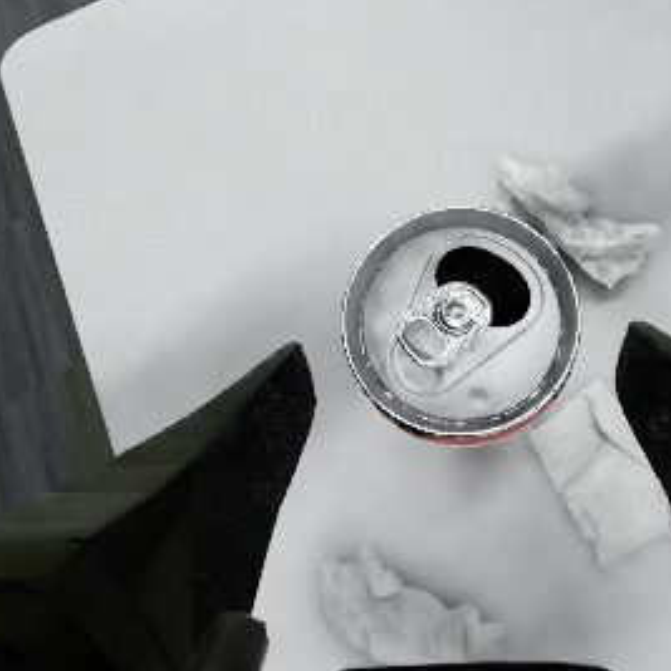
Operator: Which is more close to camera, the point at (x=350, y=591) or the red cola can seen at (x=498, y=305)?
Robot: red cola can seen at (x=498, y=305)
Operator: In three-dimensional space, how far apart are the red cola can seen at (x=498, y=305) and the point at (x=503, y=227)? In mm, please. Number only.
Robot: 21
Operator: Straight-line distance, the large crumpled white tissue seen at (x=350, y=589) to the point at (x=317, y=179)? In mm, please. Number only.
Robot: 229
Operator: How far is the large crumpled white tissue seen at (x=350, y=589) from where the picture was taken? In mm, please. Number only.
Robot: 210
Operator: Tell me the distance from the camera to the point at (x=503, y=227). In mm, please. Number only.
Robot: 96
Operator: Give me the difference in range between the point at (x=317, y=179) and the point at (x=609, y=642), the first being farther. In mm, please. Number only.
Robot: 104
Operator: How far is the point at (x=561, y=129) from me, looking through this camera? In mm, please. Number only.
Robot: 242
